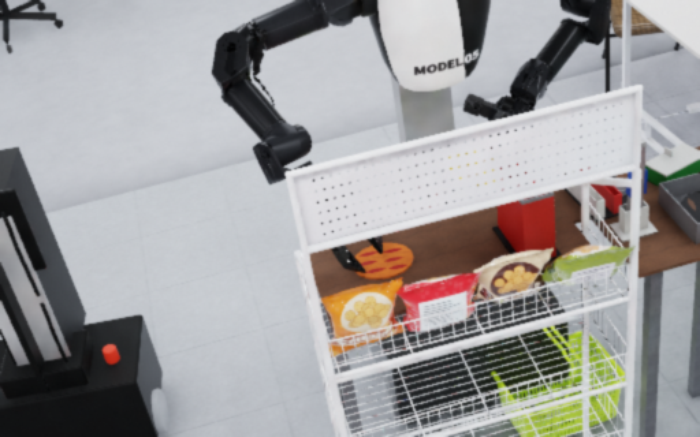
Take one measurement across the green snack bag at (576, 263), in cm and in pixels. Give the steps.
True span ≈ 18.0 cm
Edge pixels: (548, 266), (627, 258)
Span in pixels = sqrt((627 - 548)^2 + (266 - 258)^2) = 79 px
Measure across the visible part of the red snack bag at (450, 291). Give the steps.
True span ≈ 15.7 cm
Edge pixels: (404, 303), (477, 285)
Span in pixels = sqrt((477 - 404)^2 + (303 - 285)^2) = 75 px
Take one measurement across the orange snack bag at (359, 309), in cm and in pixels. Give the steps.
True span ≈ 13.7 cm
Edge pixels: (330, 317), (394, 301)
Span in pixels = sqrt((394 - 330)^2 + (317 - 301)^2) = 66 px
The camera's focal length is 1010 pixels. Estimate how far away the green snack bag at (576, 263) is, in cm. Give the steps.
Depth = focal length * true span / span in pixels = 1010 * 18.0 / 79 = 230.1 cm
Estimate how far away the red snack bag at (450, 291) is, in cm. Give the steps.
Depth = focal length * true span / span in pixels = 1010 * 15.7 / 75 = 211.4 cm
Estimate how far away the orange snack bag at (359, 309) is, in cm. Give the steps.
Depth = focal length * true span / span in pixels = 1010 * 13.7 / 66 = 209.7 cm
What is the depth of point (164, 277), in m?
3.986
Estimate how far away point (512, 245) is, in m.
2.375
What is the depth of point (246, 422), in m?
3.289
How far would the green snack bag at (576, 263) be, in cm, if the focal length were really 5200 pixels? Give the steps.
Depth = focal length * true span / span in pixels = 5200 * 18.0 / 79 = 1184.8 cm
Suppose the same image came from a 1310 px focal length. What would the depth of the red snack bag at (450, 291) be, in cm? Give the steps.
Depth = focal length * true span / span in pixels = 1310 * 15.7 / 75 = 274.2 cm
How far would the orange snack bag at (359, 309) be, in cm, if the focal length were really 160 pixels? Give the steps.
Depth = focal length * true span / span in pixels = 160 * 13.7 / 66 = 33.2 cm
